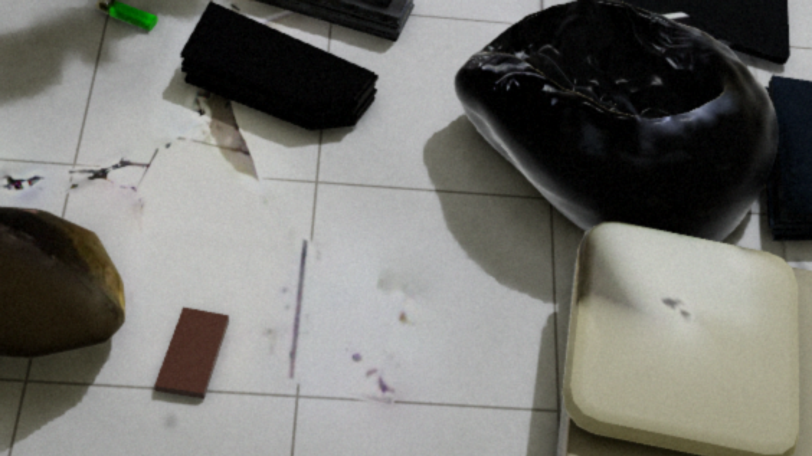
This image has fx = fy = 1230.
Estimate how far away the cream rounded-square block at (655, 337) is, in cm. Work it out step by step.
True size ≈ 25.8 cm
Opposite edges: (570, 320), (798, 366)
Apparent size = √((798 − 570)² + (366 − 320)²) = 233 px
Distance = focal length × true size / apparent size = 1230 × 25.8 / 233 = 136.2 cm
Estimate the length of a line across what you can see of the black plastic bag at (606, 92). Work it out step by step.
True size ≈ 38.1 cm
Opposite edges: (527, 15), (739, 222)
Apparent size = √((739 − 527)² + (222 − 15)²) = 296 px
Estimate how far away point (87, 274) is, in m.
1.369
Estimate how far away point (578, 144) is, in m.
1.429
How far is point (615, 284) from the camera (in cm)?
138.8
